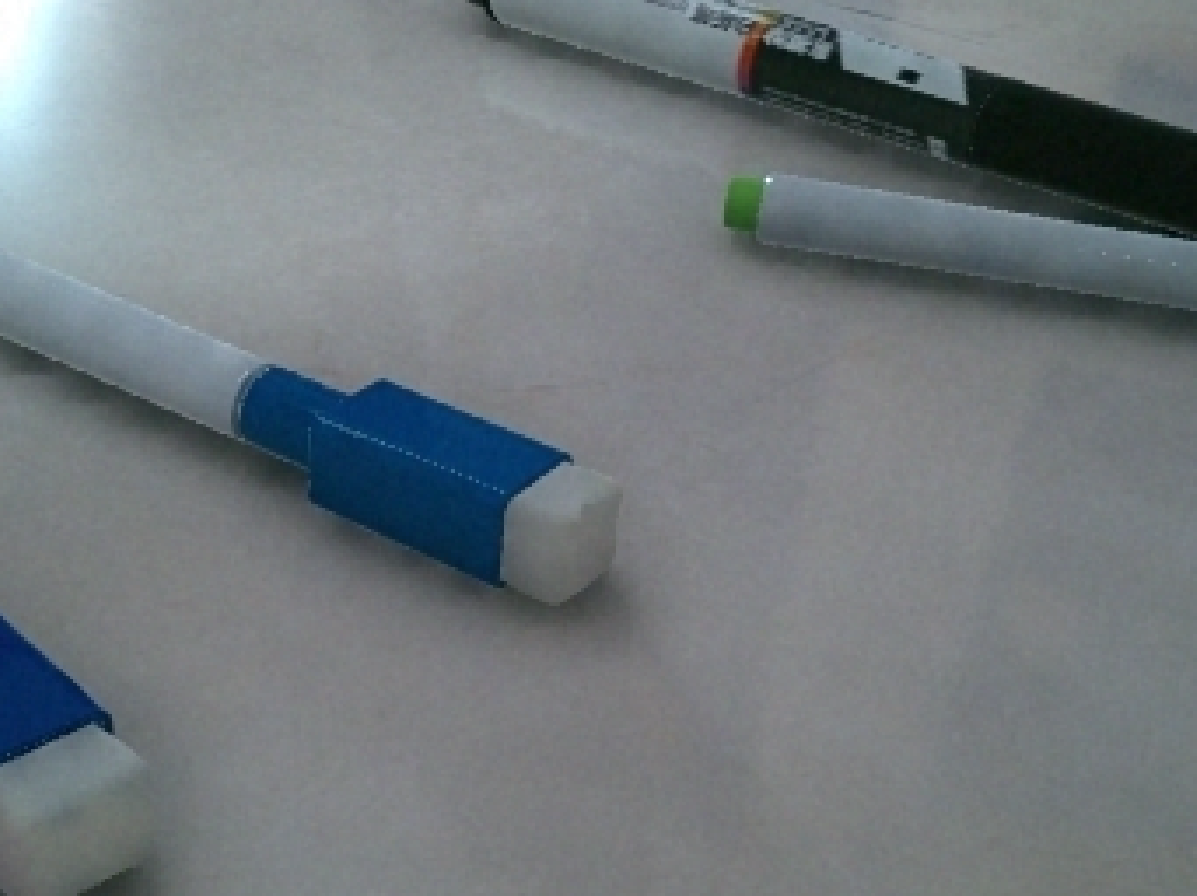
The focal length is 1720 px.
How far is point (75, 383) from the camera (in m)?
0.199
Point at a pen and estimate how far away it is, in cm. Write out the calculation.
Location: (922, 120)
Edge pixels: (713, 87), (738, 0)
Apparent span = √((738 - 713)² + (87 - 0)²) = 91 px
True span ≈ 1.6 cm
Depth = focal length × true span / apparent span = 1720 × 1.6 / 91 = 30.2 cm
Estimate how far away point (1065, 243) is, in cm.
23.6
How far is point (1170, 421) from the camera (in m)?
0.212
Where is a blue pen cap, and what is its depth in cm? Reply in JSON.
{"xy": [530, 533], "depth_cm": 16.4}
